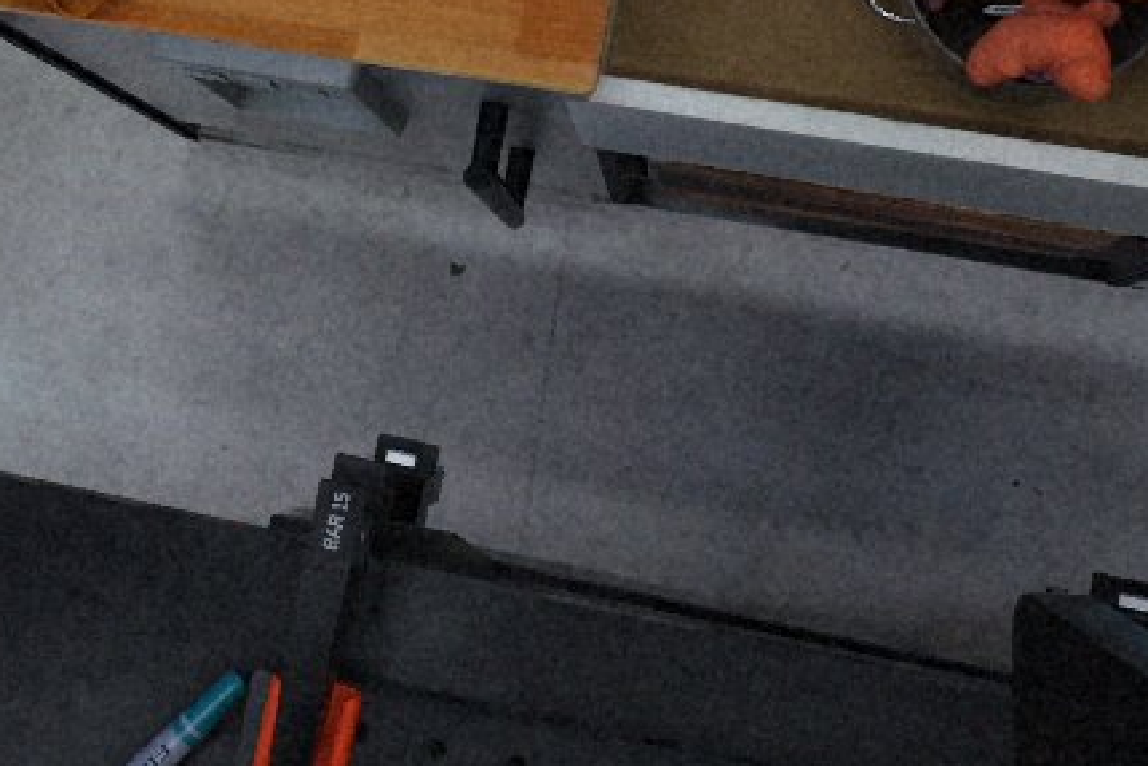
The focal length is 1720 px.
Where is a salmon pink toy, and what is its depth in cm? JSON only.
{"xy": [1071, 57], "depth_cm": 70.0}
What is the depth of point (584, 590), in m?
1.218
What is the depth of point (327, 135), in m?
1.201
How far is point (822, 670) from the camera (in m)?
0.543
